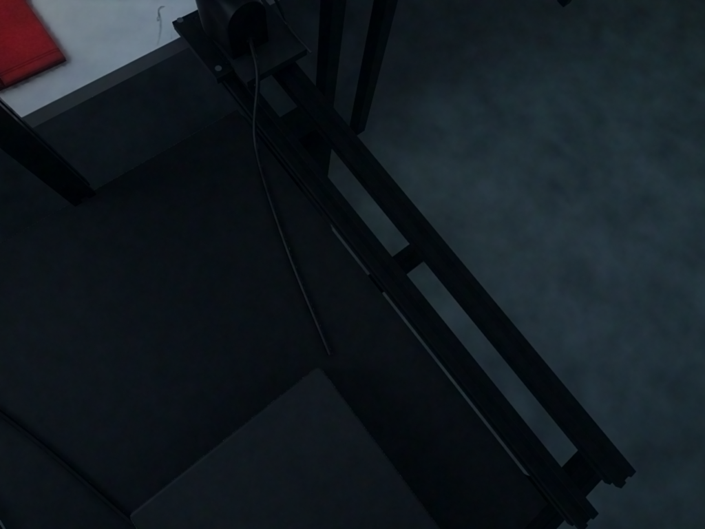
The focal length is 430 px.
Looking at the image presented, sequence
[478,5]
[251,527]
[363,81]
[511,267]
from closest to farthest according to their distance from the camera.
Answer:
[251,527], [363,81], [511,267], [478,5]

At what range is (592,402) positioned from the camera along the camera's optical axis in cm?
132.6

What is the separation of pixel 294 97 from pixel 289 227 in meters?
0.201

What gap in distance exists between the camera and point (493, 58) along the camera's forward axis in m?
1.629

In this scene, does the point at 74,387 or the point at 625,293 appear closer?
the point at 74,387

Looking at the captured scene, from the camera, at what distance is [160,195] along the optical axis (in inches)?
22.65

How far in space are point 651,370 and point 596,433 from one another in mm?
1069

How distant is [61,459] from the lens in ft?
1.567

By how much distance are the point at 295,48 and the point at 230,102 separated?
936 mm

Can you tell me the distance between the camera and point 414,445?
1.740ft

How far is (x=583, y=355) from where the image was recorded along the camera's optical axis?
1362 millimetres

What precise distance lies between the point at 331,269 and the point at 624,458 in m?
0.433

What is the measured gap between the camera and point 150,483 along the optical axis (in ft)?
1.596

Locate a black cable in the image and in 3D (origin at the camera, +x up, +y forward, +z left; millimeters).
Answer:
(309,305), at (-52, 553, 55)

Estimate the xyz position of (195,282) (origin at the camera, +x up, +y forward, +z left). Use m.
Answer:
(-0.022, 0.551, 0.200)

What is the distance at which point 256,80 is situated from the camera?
0.579 m

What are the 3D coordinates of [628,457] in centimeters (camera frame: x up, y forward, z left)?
(-57.9, 129.4, -82.8)
